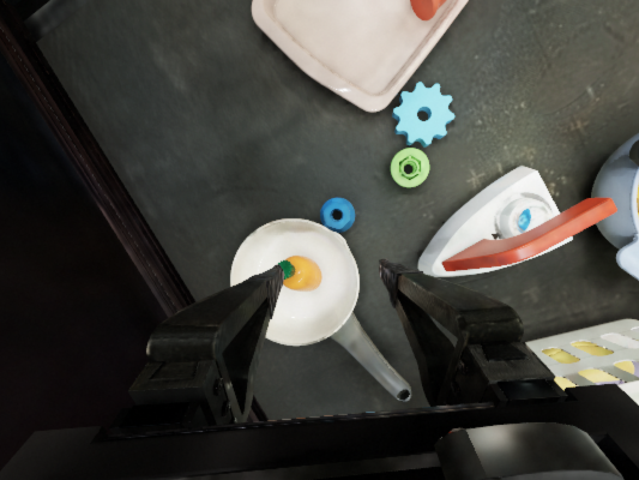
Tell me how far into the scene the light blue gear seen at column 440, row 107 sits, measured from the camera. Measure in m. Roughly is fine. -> 0.20 m or so.
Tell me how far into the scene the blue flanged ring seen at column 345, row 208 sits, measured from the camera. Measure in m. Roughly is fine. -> 0.22 m or so.
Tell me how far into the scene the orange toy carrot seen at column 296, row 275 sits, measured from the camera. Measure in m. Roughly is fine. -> 0.21 m or so.
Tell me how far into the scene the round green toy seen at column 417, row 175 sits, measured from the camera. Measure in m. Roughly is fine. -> 0.21 m or so.
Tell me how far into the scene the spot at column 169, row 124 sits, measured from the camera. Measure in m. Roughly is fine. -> 0.25 m or so.
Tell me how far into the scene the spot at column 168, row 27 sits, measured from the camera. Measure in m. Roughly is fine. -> 0.24 m or so.
